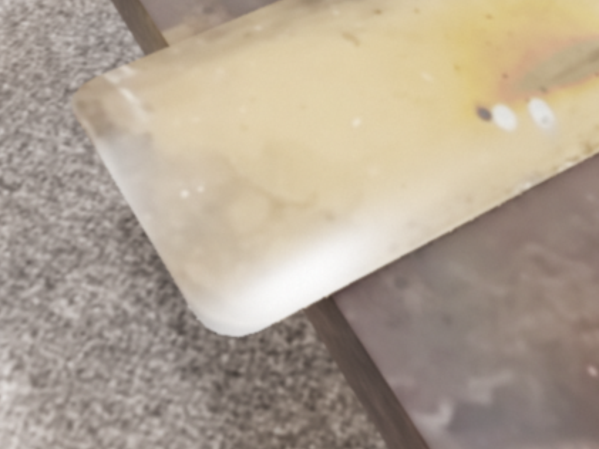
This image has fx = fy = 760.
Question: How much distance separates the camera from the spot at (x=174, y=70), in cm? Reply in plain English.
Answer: Estimated at 24.1 cm.

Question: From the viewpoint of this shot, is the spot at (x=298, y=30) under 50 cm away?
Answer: Yes

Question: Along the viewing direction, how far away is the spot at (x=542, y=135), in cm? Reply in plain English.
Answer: About 23.1 cm from the camera.

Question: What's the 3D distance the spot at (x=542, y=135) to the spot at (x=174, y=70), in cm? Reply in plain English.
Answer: About 11.7 cm, straight-line.

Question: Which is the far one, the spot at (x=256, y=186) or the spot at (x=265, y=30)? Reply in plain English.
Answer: The spot at (x=265, y=30) is more distant.

